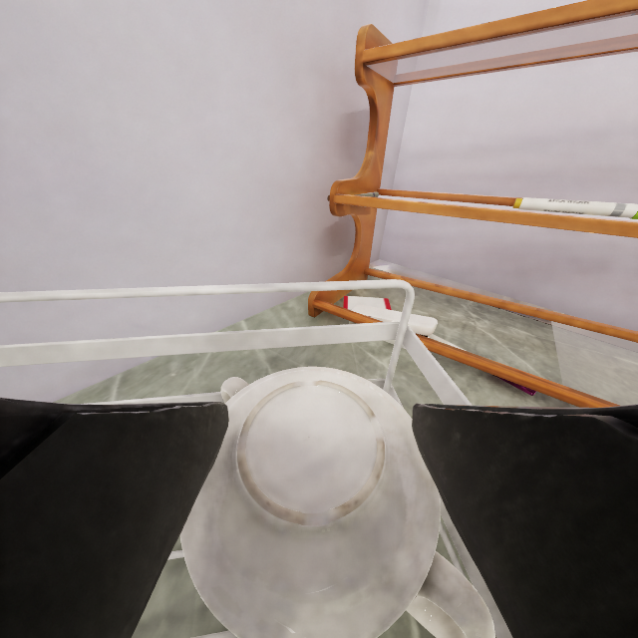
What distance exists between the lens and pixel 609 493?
0.032 metres

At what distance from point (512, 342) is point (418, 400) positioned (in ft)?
0.608

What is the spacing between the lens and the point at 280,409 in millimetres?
113

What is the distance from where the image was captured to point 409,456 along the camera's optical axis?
100mm

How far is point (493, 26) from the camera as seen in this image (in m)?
0.200

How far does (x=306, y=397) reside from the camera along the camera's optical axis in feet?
0.389

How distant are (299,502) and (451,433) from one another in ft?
0.181

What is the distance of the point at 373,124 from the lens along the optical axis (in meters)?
0.322

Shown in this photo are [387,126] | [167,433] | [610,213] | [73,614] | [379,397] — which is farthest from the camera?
[387,126]

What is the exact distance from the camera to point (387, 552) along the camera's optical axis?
0.076 metres

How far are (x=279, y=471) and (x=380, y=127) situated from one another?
0.414 meters

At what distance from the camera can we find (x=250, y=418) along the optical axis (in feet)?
0.349

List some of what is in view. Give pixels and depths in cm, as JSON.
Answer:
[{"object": "orange brown wooden shelf", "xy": [583, 343], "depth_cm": 28.7}, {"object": "white wire dish rack", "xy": [64, 348], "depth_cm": 13.4}]

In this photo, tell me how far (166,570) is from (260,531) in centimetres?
11.9

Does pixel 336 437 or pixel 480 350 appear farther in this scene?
pixel 480 350

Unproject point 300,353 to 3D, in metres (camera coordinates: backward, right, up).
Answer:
(-0.295, -0.023, -0.042)

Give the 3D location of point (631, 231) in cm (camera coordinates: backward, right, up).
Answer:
(-17.7, 23.1, 6.5)

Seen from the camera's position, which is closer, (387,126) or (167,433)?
(167,433)
